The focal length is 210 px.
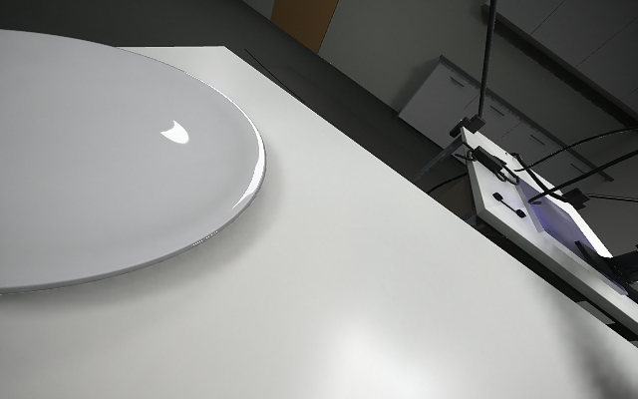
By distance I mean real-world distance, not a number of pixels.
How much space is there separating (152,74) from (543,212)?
0.947 metres

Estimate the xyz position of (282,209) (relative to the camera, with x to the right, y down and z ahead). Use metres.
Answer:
(-0.042, 0.012, 0.241)

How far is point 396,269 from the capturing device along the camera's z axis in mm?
263

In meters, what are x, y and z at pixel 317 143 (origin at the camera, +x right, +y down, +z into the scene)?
(-0.003, -0.098, 0.363)

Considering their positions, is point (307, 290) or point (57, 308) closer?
point (57, 308)

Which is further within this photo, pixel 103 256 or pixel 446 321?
pixel 446 321

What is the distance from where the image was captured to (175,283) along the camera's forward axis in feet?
0.511

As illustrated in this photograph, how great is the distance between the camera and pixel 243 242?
198 millimetres

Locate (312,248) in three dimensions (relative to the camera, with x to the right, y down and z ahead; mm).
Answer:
(-7, 54, 227)

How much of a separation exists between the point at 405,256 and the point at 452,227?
0.170 metres

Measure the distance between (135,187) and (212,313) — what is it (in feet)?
0.417

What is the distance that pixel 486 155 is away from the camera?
667mm

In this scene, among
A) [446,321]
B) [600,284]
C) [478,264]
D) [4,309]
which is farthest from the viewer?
[600,284]

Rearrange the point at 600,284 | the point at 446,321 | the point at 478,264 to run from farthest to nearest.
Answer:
the point at 600,284
the point at 478,264
the point at 446,321

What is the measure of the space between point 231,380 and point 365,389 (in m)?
0.105

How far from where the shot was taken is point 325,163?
1.106ft

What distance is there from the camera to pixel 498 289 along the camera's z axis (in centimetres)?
33.6

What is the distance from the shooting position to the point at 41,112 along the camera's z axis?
0.184 meters

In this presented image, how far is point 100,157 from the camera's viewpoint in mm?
182

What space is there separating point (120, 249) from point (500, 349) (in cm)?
40.6

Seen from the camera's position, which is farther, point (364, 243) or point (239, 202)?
point (364, 243)

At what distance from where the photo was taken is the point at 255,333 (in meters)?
0.159

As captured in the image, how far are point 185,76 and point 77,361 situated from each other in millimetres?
302
